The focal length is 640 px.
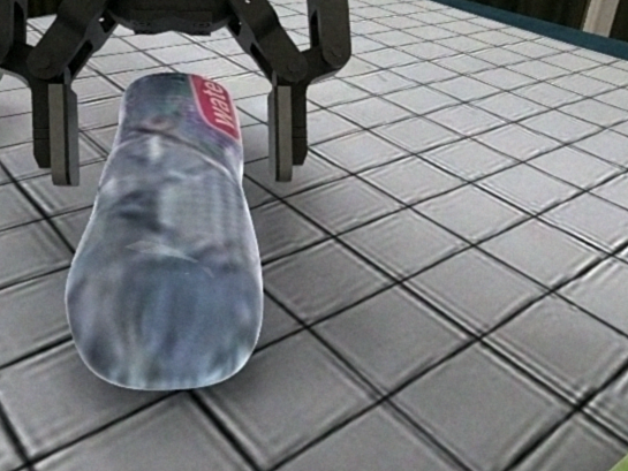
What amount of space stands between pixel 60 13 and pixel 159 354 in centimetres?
13.4

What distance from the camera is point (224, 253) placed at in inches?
6.87

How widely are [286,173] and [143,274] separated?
0.323 feet

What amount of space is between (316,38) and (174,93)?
6.5 centimetres

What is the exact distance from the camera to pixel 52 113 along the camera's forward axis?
0.23 meters

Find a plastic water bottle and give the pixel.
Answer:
[194,275]

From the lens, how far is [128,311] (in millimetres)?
170

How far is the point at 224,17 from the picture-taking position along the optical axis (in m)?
0.25

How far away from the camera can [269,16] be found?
24.2 cm

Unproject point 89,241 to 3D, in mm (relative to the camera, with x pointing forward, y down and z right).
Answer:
(177, 2, -63)

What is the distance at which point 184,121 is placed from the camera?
9.67 inches

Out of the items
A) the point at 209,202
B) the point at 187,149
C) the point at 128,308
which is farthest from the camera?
the point at 187,149

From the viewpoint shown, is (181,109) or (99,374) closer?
(99,374)

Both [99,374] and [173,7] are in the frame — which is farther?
[173,7]

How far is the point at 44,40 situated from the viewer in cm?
23.1

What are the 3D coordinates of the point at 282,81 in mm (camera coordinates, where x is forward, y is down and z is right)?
(253, -62, -12)

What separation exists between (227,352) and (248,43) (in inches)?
5.33

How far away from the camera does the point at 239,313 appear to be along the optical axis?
0.18 metres
